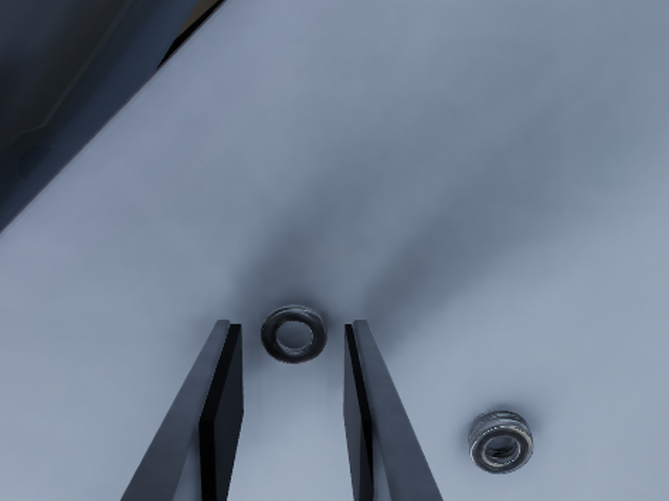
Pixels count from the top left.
How far do you reckon the metal ring @ <478, 460> is from the small dark metal washer @ <279, 355>? I need it in cm. Answer: 7
I need to know: is the metal ring @ <478, 460> over 24 cm from the camera? Answer: No
Please tell me the depth of the small dark metal washer @ <279, 355> as seen from the camera. I need it in cm. Answer: 18
If you stretched a string from point <241, 137> straight to point <200, 194>, how long would it be? I need it in cm. Answer: 2
Along the viewing direction, how far away is point <410, 4>? I need it in cm. Answer: 14
